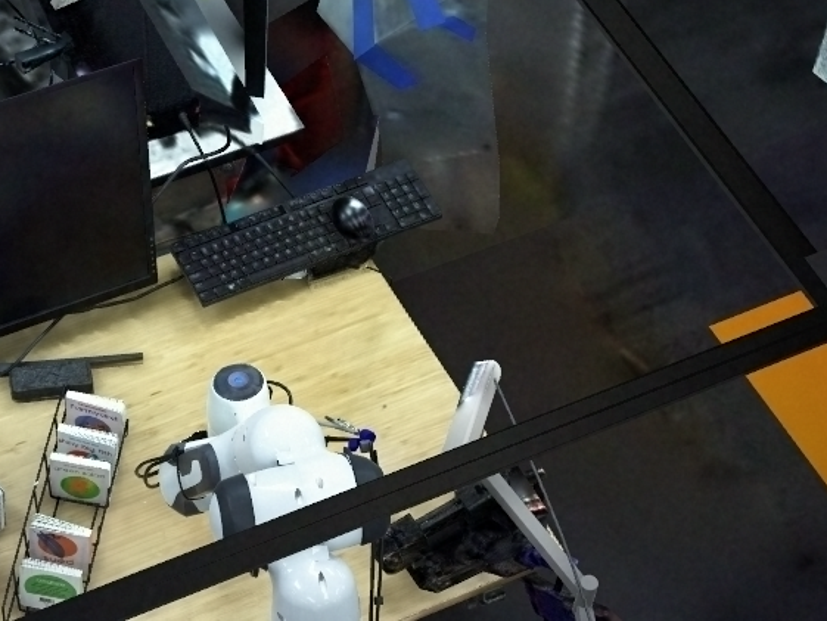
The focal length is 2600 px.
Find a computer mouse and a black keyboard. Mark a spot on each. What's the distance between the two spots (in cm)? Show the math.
Computer mouse: at (342, 210), depth ≈ 411.9 cm
Black keyboard: at (243, 261), depth ≈ 408.3 cm
Difference in the image plane ≈ 17.6 cm
Depth difference = 411.9 − 408.3 = 3.6 cm
Distance = √(difference in the image plane² + depth difference²) = √(17.6² + 3.6²) = 18.0 cm
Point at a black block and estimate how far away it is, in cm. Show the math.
Position in the image: (81, 378)
Opposite edges: (9, 386), (92, 376)
Span in the image = √((92 − 9)² + (386 − 376)²) = 84 px
True span ≈ 12.8 cm
Distance from the camera = focal length × true span ÷ span in the image = 2600 × 12.8 ÷ 84 = 396.2 cm
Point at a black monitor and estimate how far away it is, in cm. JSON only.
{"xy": [5, 174], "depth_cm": 378.1}
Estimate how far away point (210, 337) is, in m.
4.08
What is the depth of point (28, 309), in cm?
396.1
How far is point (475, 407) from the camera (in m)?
3.44
